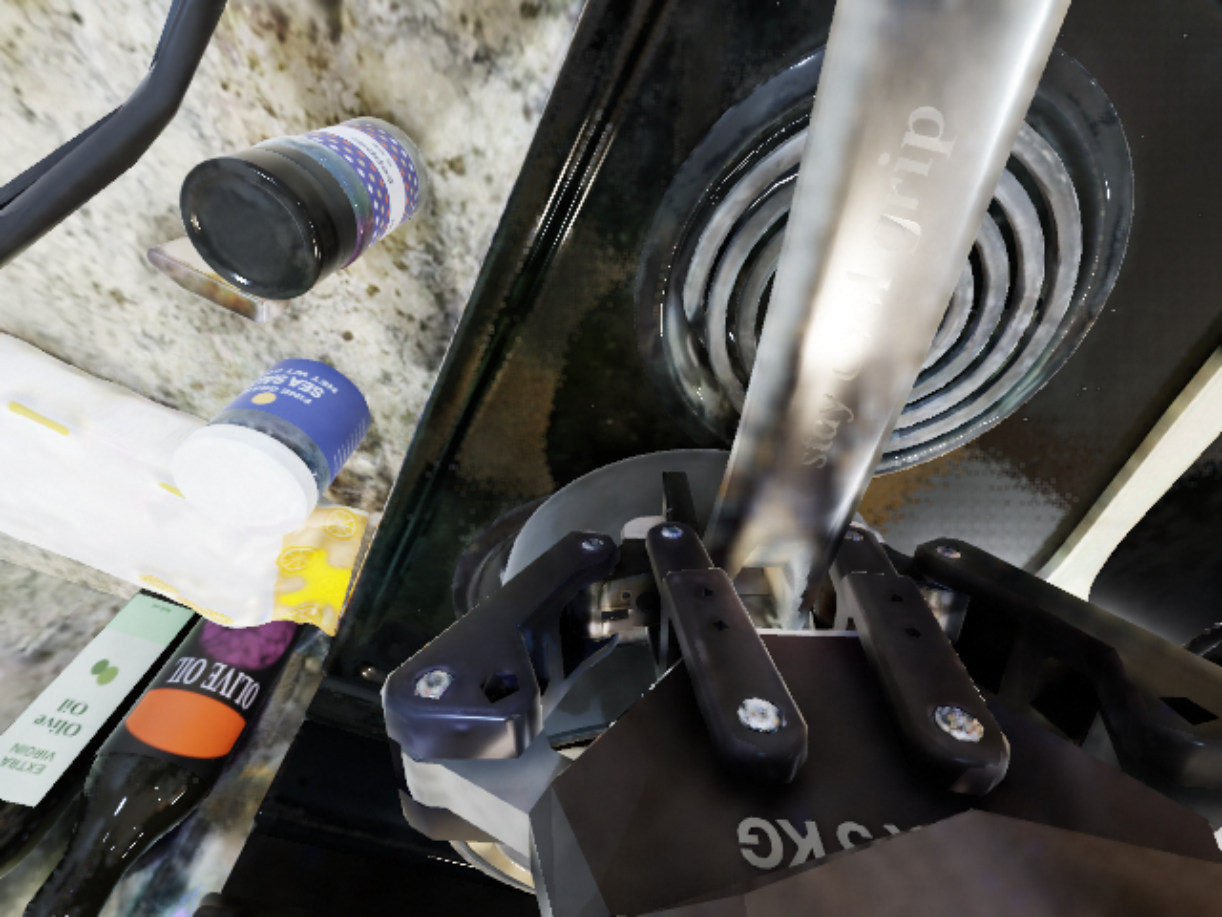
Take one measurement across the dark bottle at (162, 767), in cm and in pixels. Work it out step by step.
Physical size ≈ 6.9 cm
Endpoints: (114, 730), (202, 798)
Apparent size = sqrt((202 - 114)^2 + (798 - 730)^2) = 111 px
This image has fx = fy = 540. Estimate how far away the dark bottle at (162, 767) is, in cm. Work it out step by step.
Distance = focal length * physical size / apparent size = 540 * 6.9 / 111 = 33.6 cm
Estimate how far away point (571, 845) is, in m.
0.063
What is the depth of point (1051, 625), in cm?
9.7
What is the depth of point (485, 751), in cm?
7.9
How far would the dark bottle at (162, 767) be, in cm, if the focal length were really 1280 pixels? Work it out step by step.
Distance = focal length * physical size / apparent size = 1280 * 6.9 / 111 = 79.6 cm
